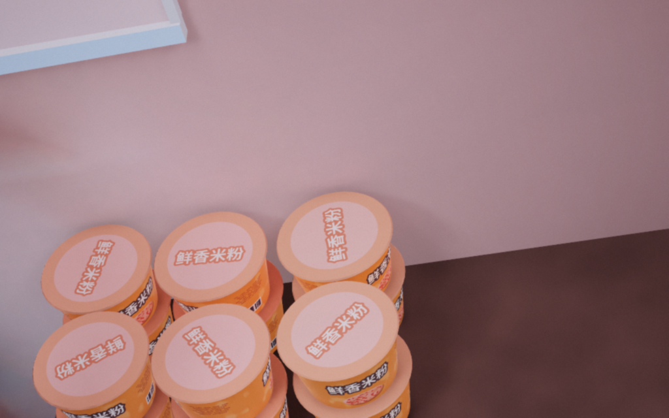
Query: What's the depth of the orange food tub at x=87, y=363 in this frame (metres)? Round it. Use a full sentence.
Result: In camera coordinates, the orange food tub at x=87, y=363 has a depth of 1.9 metres.
Query: Estimate the camera's range to the surface at x=396, y=417. Measure in metres. Round it. Use a full sentence.
Result: From where the picture was taken, the surface at x=396, y=417 is about 1.9 metres away.
Query: How far is the surface at x=204, y=343 from me, looking through this camera (metres)? Round it. Use a full sentence.
Result: The camera depth at the surface at x=204, y=343 is 1.9 metres.
Query: I want to know how far the surface at x=158, y=372 is from the camera. Measure in metres. Round it. Use a full sentence.
Result: The camera's distance to the surface at x=158, y=372 comes out to 1.9 metres.
Query: How much distance separates the camera from the surface at x=54, y=267 (metres)? Round it. Use a full sentence.
Result: The surface at x=54, y=267 has a depth from the camera of 2.0 metres.
Query: Can you tell how far the surface at x=121, y=411 is from the camera (metres)? Round it. Use a full sentence.
Result: As far as I can tell, the surface at x=121, y=411 is 1.9 metres from the camera.
Query: I'm wondering how far the orange food tub at x=87, y=363 is from the surface at x=54, y=267. Measure in metres. Round it. Use a full sentence.
Result: The estimated distance from the orange food tub at x=87, y=363 to the surface at x=54, y=267 is 0.2 metres.
